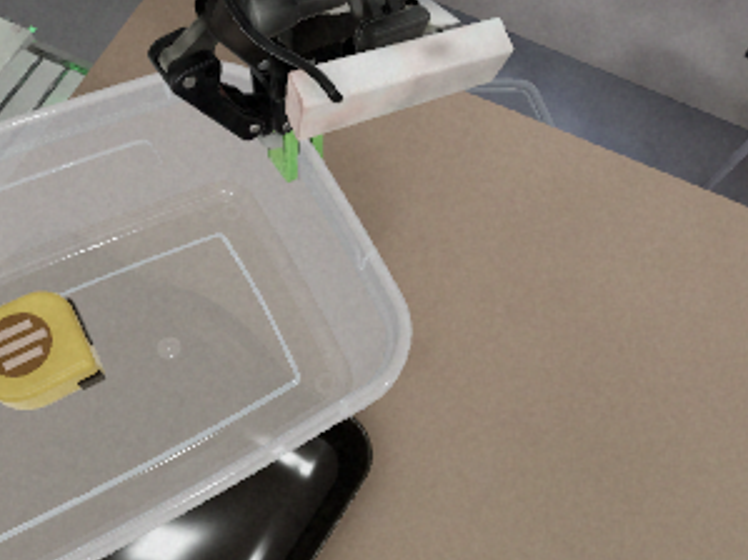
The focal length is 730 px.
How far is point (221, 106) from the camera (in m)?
0.328
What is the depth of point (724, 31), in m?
1.952
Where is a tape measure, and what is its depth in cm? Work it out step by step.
Position in the image: (33, 373)
Endpoints: (9, 302), (50, 402)
Size in pixels = √((50 - 9)² + (402 - 302)²) = 108 px
Real size ≈ 5.9 cm
Depth = focal length · real size / size in pixels = 730 · 5.9 / 108 = 39.9 cm
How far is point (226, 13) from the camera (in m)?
0.298
